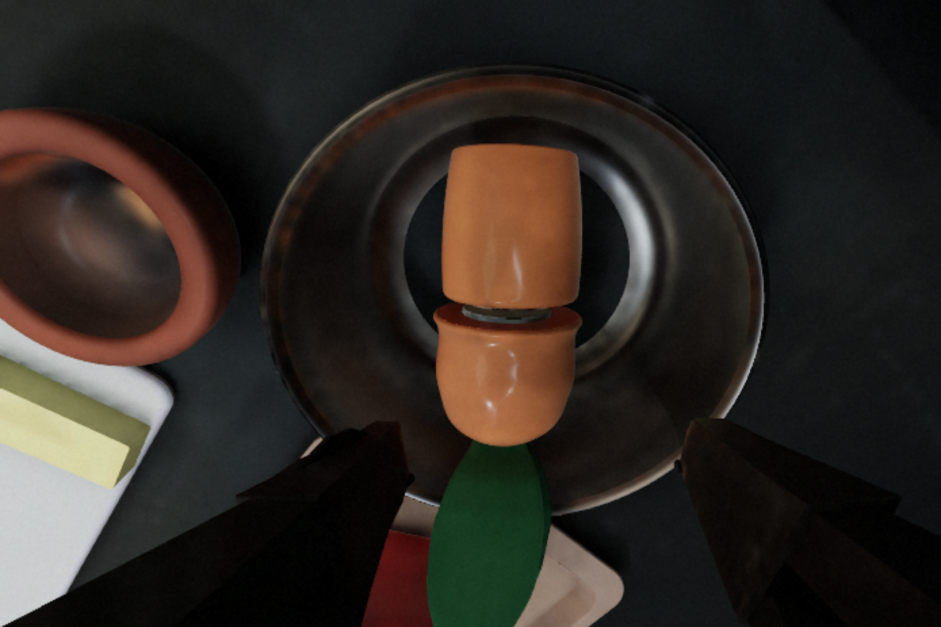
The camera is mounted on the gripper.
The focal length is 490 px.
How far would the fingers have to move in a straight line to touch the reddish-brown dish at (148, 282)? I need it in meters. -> 0.133 m.
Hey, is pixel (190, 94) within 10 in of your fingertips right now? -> yes
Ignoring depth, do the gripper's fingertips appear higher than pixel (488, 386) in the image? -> No.
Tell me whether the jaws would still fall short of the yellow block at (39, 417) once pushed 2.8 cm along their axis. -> yes
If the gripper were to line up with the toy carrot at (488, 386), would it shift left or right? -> I'd say left.
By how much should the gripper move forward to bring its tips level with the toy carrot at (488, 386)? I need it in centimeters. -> 2.5 cm more.
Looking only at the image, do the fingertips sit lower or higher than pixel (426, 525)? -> In the image, the fingertips appear higher than pixel (426, 525).
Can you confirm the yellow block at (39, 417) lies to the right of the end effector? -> no
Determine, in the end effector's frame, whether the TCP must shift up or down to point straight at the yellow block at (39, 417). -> The gripper should go down.
